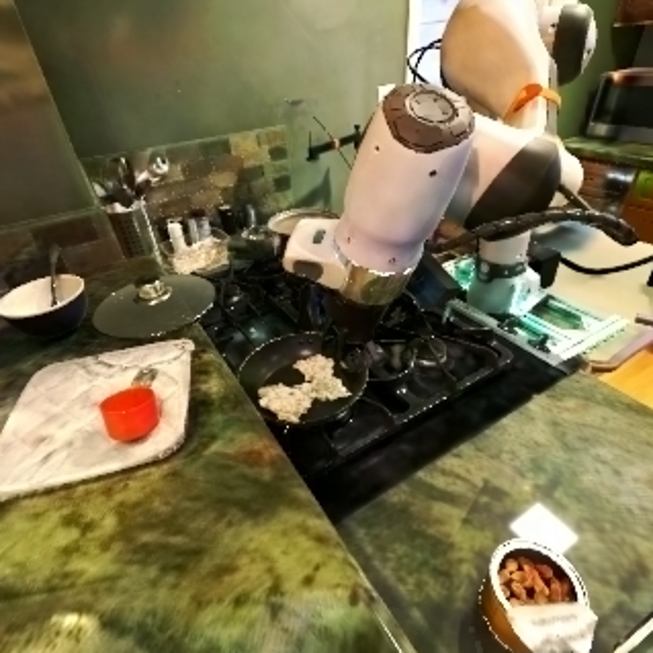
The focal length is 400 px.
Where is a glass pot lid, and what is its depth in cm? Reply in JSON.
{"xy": [170, 314], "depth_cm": 59.6}
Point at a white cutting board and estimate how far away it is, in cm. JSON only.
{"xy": [52, 449], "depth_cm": 41.5}
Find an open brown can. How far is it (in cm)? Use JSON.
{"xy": [523, 594], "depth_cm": 38.9}
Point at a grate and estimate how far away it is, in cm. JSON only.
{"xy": [387, 424], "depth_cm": 59.0}
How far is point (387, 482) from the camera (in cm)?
55.5
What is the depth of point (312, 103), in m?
1.357
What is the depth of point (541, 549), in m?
0.413
